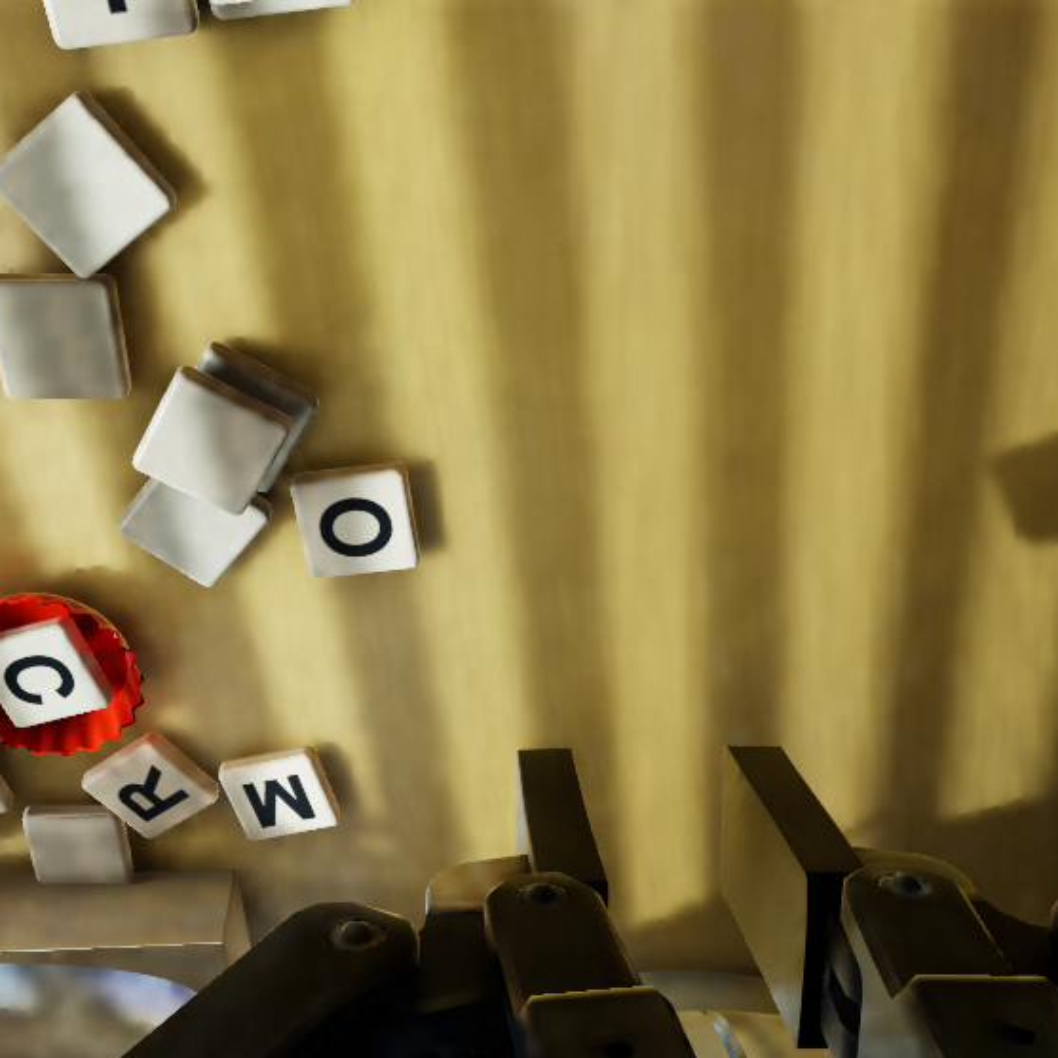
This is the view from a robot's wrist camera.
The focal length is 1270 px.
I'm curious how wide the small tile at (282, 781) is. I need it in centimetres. 1.9 cm, roughly.
